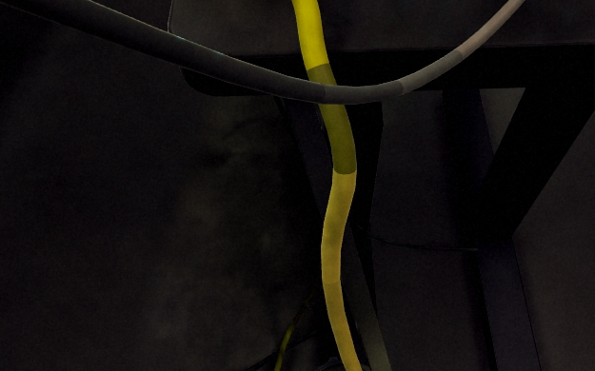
- farther from camera (the surface at <485, 331> vs the surface at <443, 190>): surface at <443, 190>
- the surface at <328, 146> vs the surface at <50, 307> closest: surface at <50, 307>
- the surface at <307, 149> range from camera (mm): 251
- range to the surface at <375, 263> (mm): 1003
- the surface at <176, 168> camera range (mm): 1124
